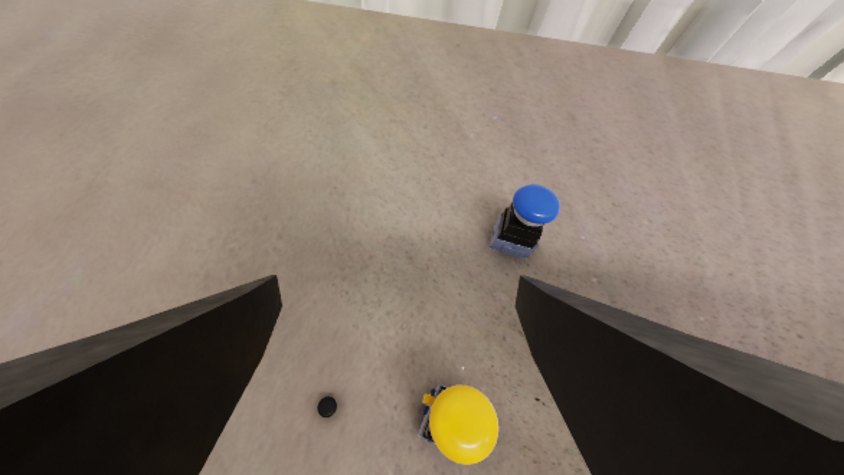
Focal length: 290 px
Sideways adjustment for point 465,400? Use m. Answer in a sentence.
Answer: The side offset from the fingertips to point 465,400 works out to 0.038 m right.
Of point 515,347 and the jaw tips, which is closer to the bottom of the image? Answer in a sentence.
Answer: Point 515,347 is nearer the bottom of the image than the jaw tips.
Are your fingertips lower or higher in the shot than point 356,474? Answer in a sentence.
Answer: The fingertips are higher in the shot.
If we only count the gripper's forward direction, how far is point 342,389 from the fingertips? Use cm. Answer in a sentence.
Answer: Along where the gripper points, the separation between its tips and point 342,389 is 10.3 cm.
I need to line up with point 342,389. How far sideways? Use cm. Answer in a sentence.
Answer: Laterally, point 342,389 lies away from the gripper tips by 4.9 cm left.
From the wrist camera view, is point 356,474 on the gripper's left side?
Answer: yes
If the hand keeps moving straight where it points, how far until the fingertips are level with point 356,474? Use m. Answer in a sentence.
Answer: In the pointing direction, the distance still to close between the jaws and point 356,474 is 0.061 m.
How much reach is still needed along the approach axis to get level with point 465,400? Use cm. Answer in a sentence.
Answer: Counting only the direction the gripper points, point 465,400 is ahead of the jaw tips by 5.4 cm.
